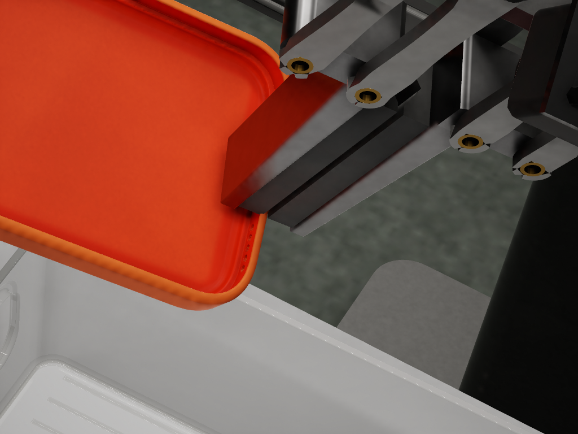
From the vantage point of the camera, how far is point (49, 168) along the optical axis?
1.638 feet

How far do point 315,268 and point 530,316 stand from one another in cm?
51.0

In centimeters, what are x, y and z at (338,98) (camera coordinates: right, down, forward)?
(1.2, -2.8, 46.7)

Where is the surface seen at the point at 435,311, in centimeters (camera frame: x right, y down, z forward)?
(10.9, 7.1, 150.0)

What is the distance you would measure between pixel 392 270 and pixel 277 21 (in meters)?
0.32

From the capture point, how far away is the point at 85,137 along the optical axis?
506mm

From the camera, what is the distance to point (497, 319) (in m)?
1.09

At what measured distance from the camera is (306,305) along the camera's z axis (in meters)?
1.54

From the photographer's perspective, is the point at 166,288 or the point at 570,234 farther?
the point at 570,234

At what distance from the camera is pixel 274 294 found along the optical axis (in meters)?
1.54

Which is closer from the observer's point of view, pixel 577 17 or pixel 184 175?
pixel 577 17

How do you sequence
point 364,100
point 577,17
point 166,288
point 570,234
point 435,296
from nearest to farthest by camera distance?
point 577,17 < point 364,100 < point 166,288 < point 570,234 < point 435,296

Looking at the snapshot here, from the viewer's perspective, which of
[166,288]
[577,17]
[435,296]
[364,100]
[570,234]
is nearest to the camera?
[577,17]

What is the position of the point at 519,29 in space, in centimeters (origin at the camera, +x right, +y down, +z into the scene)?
(5.4, -4.4, 47.5)

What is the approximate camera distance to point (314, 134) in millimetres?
481

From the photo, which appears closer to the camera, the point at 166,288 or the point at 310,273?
the point at 166,288

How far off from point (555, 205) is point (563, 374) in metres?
0.12

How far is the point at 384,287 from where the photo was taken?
1.51 m

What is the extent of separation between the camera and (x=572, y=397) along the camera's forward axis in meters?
1.09

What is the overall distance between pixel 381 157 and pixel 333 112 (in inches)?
0.90

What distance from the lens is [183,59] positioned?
0.53 metres

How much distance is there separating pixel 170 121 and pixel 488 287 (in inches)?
42.58

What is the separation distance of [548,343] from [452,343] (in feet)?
1.33
